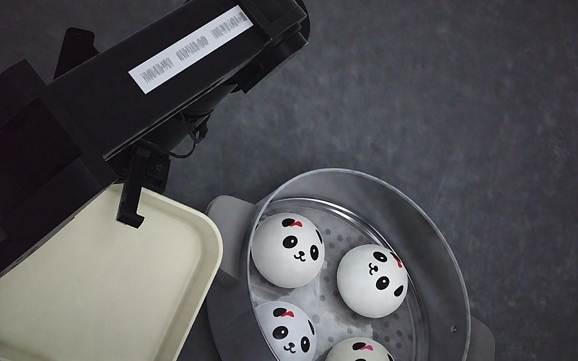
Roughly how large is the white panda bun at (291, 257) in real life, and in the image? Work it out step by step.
Physical size ≈ 6.9 cm
Edge pixels: (271, 216), (305, 284)
Apparent size = √((305 - 271)² + (284 - 216)²) = 76 px
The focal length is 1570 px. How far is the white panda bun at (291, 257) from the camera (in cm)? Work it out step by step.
Distance = focal length × physical size / apparent size = 1570 × 6.9 / 76 = 142.5 cm
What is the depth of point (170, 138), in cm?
115.4
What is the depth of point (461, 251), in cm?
158.8
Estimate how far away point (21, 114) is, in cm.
89.1
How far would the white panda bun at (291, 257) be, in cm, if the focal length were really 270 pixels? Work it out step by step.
Distance = focal length × physical size / apparent size = 270 × 6.9 / 76 = 24.5 cm
